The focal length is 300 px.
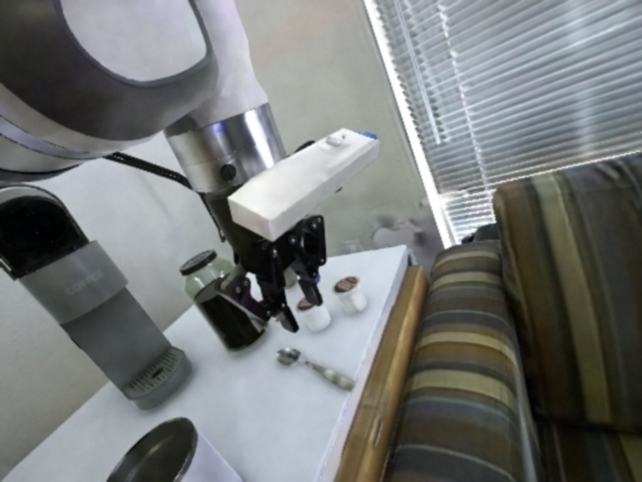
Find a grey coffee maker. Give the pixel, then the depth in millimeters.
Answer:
(74,275), 427 millimeters

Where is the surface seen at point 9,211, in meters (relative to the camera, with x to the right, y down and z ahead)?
(-0.427, -0.040, 0.412)

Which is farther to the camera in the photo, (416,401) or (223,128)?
(416,401)

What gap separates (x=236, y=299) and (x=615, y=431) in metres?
0.549

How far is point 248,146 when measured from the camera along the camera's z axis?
225 mm

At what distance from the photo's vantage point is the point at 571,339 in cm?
40.7

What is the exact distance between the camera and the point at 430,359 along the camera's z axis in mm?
407

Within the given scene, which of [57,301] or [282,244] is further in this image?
[57,301]

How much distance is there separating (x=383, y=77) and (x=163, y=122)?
809 mm

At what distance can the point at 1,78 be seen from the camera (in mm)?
115

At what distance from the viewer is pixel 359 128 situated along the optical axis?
3.040ft

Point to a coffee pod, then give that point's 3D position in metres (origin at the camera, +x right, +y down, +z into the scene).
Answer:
(321, 319), at (0.001, 0.126, 0.484)

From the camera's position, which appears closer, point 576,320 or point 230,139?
point 230,139

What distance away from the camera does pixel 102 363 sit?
0.523 metres

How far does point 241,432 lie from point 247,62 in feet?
1.332

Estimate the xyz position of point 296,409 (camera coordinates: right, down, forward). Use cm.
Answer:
(-3.0, 20.8, 37.1)

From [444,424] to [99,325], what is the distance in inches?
22.05

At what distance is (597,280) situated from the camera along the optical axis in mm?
384

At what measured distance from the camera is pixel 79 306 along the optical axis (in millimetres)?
432

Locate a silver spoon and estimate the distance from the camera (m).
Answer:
(294, 354), 0.462 m
